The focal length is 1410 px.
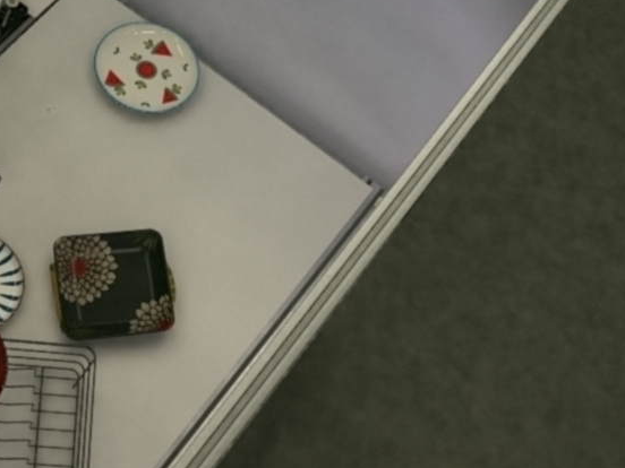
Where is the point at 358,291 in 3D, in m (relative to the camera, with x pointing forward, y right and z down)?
(3.516, 0.114, 0.142)

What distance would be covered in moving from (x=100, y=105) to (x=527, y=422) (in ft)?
4.68

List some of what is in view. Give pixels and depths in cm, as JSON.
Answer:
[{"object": "black square plate", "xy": [131, 283], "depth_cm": 249.3}, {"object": "white plate", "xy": [140, 81], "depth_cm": 268.1}]

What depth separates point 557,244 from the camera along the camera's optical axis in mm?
3734

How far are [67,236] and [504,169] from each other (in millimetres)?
1628

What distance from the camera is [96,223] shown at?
256.5cm

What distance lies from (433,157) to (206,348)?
1033mm

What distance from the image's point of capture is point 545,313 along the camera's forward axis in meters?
3.63

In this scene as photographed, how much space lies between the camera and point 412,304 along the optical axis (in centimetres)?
354.1

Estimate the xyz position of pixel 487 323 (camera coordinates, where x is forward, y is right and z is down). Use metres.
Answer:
(3.575, 0.443, 0.228)

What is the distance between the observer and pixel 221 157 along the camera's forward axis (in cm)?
269.2

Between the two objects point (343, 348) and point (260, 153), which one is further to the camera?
point (343, 348)

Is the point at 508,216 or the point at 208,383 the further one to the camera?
the point at 508,216

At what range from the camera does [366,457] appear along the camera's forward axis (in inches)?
131.29

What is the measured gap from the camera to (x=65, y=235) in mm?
2538

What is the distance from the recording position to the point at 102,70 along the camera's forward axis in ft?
8.75

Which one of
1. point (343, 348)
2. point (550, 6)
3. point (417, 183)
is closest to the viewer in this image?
point (417, 183)

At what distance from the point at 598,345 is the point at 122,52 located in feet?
5.18
